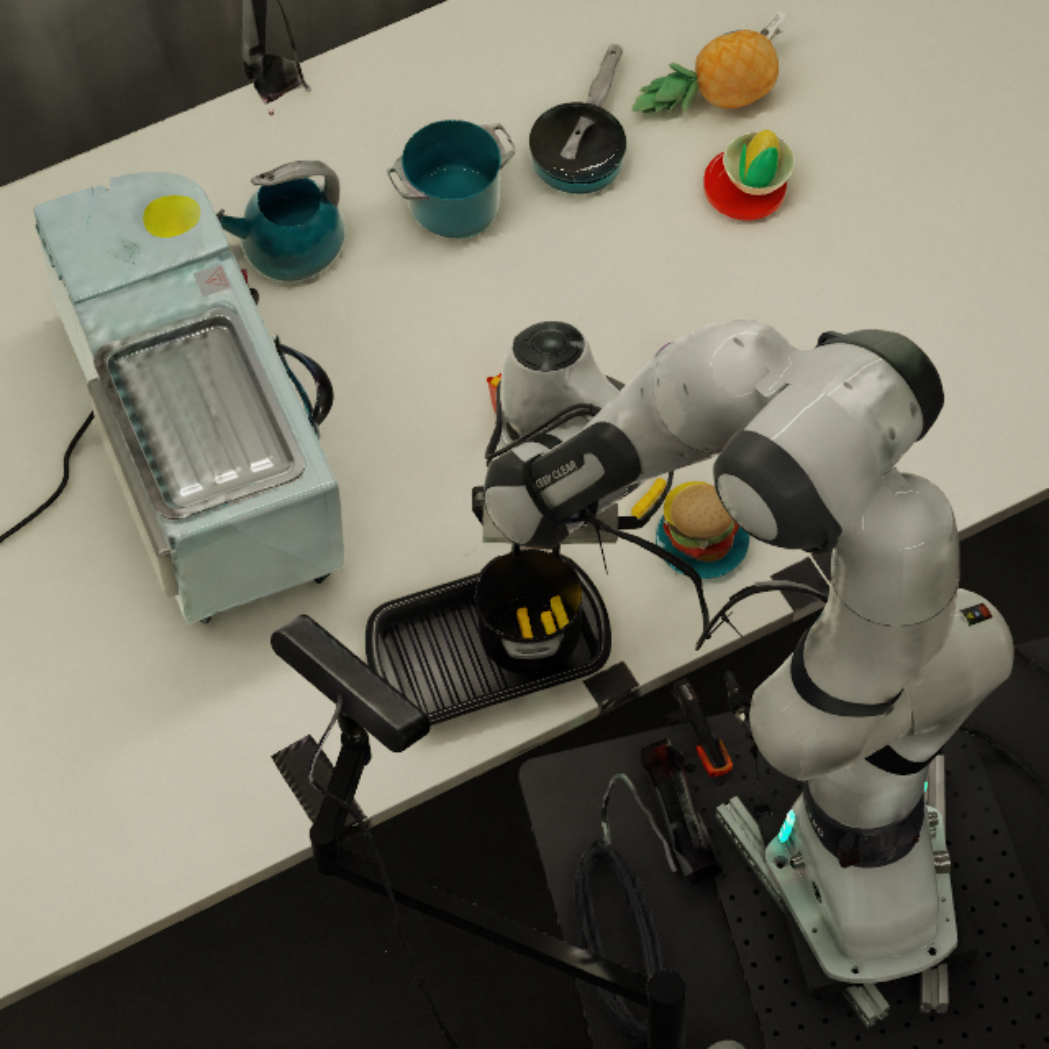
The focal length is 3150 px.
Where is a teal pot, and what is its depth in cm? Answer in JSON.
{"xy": [430, 169], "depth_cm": 365.2}
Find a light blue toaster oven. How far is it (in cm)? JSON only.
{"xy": [148, 240], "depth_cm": 335.7}
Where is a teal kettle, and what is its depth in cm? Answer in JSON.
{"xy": [290, 227], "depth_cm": 352.8}
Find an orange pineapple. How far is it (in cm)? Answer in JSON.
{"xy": [733, 54], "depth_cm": 364.2}
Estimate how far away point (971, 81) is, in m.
3.72
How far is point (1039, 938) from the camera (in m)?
3.15
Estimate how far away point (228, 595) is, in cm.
331.2
